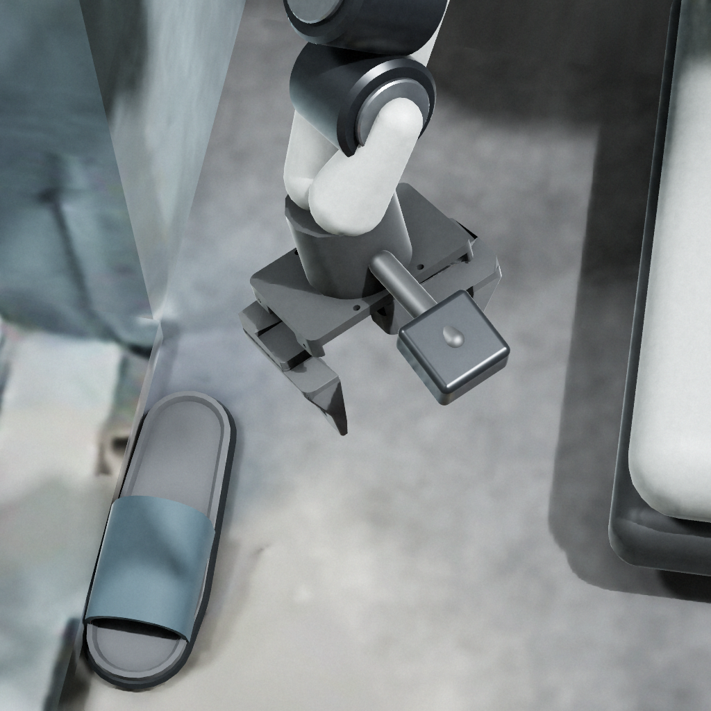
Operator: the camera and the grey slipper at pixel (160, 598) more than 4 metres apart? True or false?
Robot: false
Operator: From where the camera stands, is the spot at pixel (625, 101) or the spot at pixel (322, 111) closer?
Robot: the spot at pixel (322, 111)
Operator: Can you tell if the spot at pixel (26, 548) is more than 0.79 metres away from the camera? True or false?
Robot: true
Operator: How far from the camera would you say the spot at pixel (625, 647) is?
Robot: around 1.8 metres
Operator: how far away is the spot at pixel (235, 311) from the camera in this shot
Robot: around 1.9 metres
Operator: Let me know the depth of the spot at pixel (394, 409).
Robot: around 1.9 metres
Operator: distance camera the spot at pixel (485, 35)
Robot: around 2.0 metres
